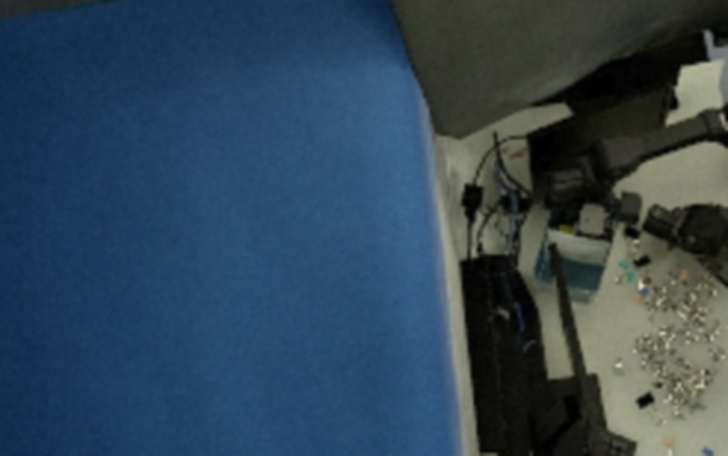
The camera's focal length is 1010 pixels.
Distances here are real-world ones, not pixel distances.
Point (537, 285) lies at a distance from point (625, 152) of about 1.2 feet.
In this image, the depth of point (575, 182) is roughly 6.1 feet.
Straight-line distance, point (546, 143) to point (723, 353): 1.8 feet.
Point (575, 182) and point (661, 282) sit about 1.1 feet from each other.
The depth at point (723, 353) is 6.4 feet.
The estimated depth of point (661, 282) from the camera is 6.7 feet.
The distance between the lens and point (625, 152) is 5.9 feet.
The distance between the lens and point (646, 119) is 6.3 feet.
